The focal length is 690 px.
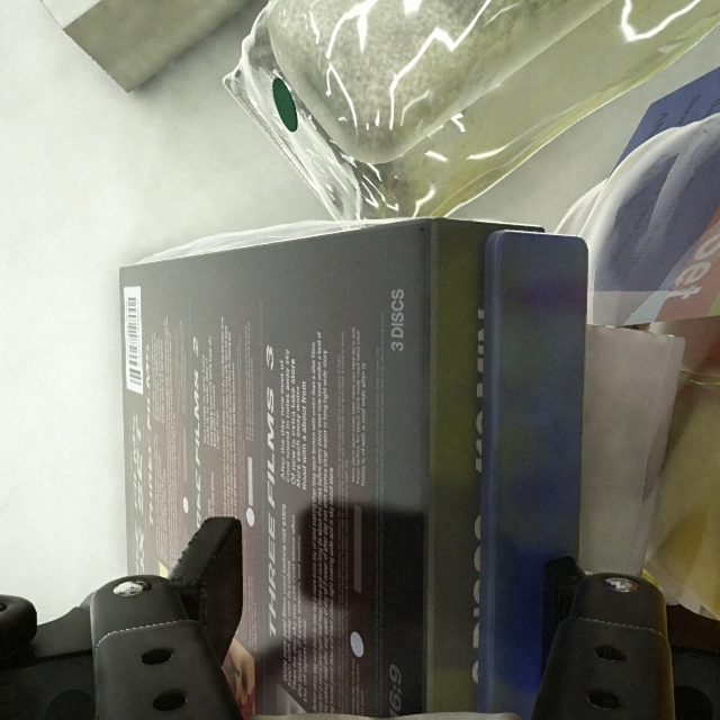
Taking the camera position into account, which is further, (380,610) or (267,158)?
(267,158)

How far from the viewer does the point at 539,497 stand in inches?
4.38

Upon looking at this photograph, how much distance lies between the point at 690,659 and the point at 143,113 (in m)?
0.23

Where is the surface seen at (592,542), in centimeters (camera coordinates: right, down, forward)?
(5.1, 4.0, 15.1)

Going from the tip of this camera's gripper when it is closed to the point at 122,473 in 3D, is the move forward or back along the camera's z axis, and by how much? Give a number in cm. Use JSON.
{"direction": "forward", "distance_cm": 11.0}

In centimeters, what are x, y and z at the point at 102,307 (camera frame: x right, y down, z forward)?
(-9.3, -1.9, 25.2)

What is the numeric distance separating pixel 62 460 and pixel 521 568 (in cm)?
19.9

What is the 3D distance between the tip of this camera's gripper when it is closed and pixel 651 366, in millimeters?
72

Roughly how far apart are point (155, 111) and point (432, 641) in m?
0.21

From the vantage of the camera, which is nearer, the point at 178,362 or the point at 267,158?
the point at 178,362

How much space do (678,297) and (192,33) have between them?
0.18 meters

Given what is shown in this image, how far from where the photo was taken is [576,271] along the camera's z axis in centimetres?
11.2

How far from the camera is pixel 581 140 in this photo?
252 millimetres

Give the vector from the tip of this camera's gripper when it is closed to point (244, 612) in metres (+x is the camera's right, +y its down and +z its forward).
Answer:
(-0.029, 0.017, 0.014)

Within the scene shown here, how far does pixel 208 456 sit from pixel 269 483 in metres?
0.04

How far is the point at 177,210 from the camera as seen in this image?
0.820 feet

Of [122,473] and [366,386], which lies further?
[122,473]

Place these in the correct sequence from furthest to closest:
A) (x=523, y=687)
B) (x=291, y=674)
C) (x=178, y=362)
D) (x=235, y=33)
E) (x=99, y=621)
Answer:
(x=235, y=33), (x=178, y=362), (x=291, y=674), (x=523, y=687), (x=99, y=621)

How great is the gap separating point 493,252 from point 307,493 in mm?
59

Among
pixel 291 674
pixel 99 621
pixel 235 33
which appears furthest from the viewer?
pixel 235 33

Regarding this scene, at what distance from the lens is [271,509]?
0.15 meters

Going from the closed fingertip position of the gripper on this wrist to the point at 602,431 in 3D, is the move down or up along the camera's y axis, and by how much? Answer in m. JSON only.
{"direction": "up", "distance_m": 0.026}

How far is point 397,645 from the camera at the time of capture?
0.11m

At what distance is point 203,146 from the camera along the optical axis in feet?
0.81

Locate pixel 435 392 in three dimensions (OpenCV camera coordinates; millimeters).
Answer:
(11, 5, 101)

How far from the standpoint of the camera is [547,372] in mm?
110

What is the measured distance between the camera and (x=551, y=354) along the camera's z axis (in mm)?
111
